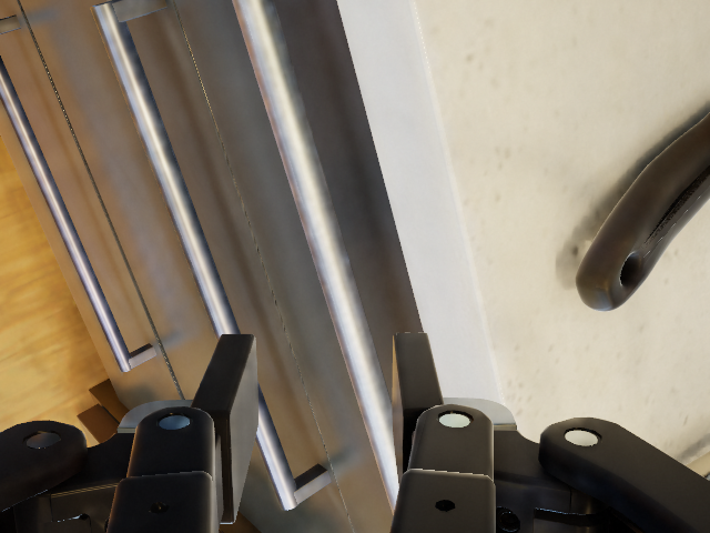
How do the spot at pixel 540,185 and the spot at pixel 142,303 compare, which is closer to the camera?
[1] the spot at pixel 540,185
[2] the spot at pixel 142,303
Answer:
[1] the spot at pixel 540,185
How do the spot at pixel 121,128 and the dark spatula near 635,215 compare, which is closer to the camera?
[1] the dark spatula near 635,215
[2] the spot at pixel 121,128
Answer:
[1] the dark spatula near 635,215
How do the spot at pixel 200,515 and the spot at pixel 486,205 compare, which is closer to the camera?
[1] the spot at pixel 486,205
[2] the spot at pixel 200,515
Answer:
[2] the spot at pixel 200,515
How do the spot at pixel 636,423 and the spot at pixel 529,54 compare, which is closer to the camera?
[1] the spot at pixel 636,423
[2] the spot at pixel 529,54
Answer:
[2] the spot at pixel 529,54
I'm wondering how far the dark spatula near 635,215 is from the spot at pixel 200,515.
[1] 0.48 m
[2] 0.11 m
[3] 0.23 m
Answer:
[3] 0.23 m
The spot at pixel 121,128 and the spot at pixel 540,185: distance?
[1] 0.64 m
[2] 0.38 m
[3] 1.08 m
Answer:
[2] 0.38 m
